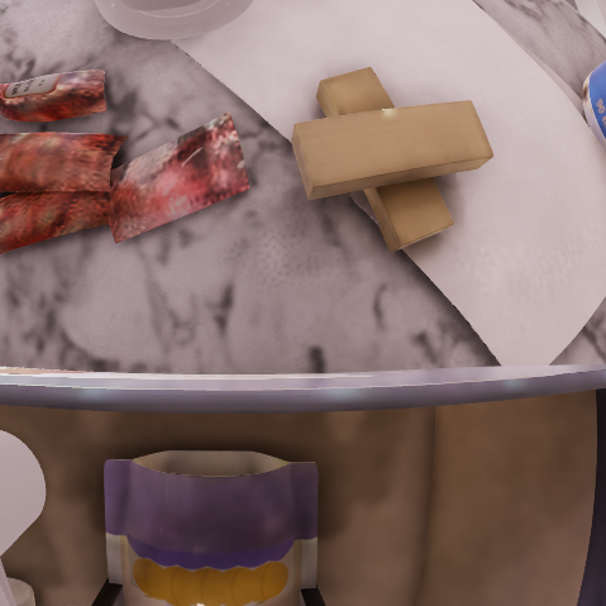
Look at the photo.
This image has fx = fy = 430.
* **nearest to cam (point (254, 63)|point (98, 561)):** Point (98, 561)
* **point (496, 134) observed depth:** 0.184 meters
* **point-to-point distance the wooden block @ (411, 211)–the sachet @ (191, 172):** 0.087 meters
* **point (98, 561)–point (378, 96) distance:** 0.224 meters
* **camera-to-sachet @ (191, 172) distance:** 0.160 meters
* **measured depth of the wooden block @ (411, 211):** 0.161 meters
* **straight-line distance point (496, 134) to point (415, 485):** 0.161 meters
* **point (378, 96) depth from viewpoint:** 0.164 meters
